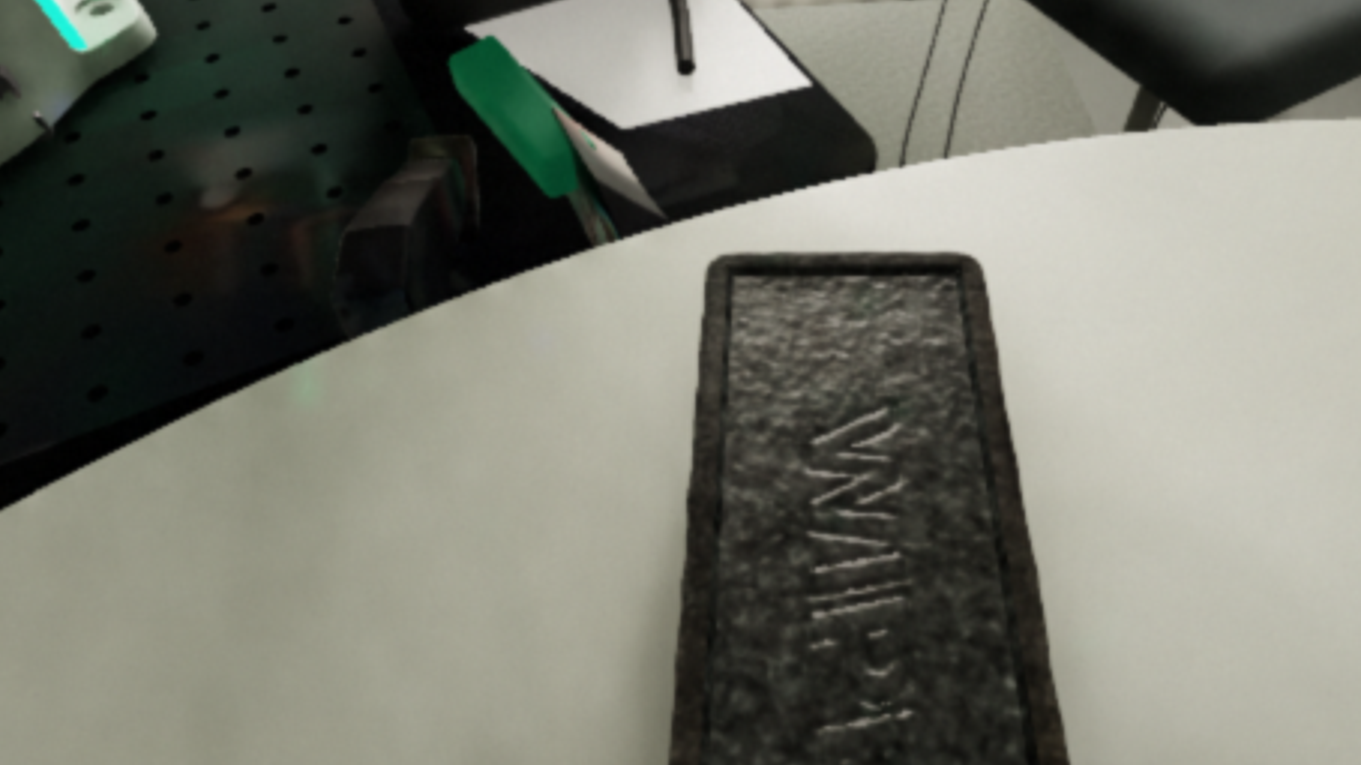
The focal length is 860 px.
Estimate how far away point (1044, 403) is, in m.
0.171
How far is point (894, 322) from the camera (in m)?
0.144
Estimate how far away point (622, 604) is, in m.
0.148
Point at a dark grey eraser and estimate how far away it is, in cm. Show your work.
Position in the image: (855, 487)
Edge pixels: (681, 591), (1040, 591)
Size in the image = 1040 - 681 = 359 px
Actual size ≈ 4.8 cm
Distance = focal length · actual size / size in the image = 860 · 4.8 / 359 = 11.5 cm
